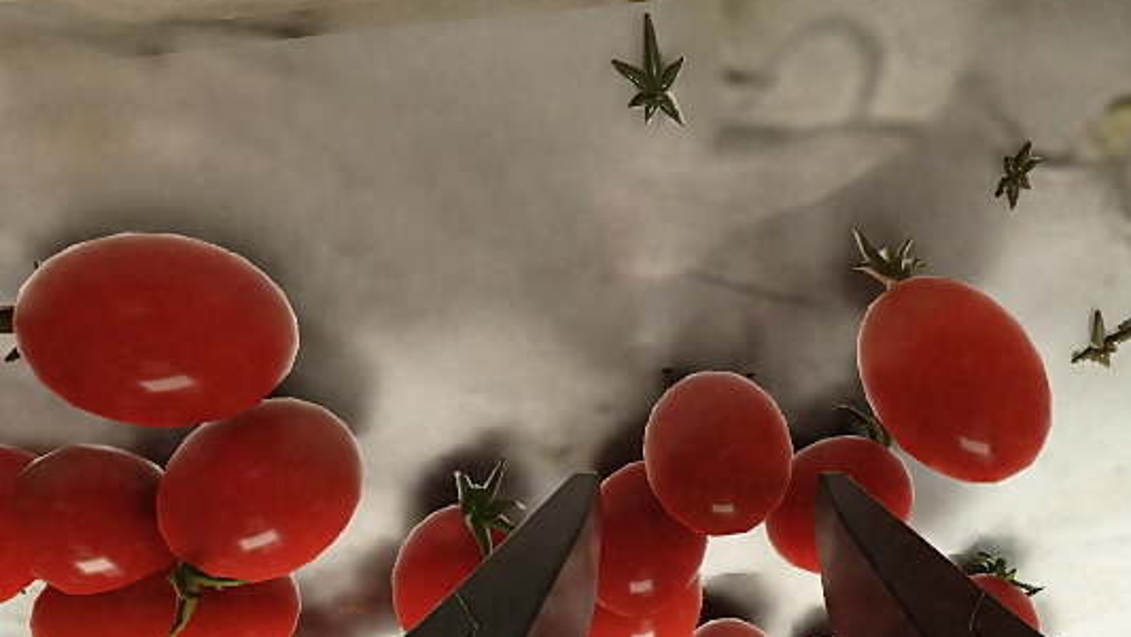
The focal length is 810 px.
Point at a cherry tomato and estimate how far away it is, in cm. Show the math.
Pixel: (701, 461)
Edges: (718, 371), (718, 536)
Span in the image = 536 - 371 = 165 px
Real span ≈ 2.7 cm
Distance from the camera = focal length · real span / span in the image = 810 · 2.7 / 165 = 13.3 cm
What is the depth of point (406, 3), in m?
0.10
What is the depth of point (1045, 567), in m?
0.20
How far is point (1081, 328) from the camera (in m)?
0.16
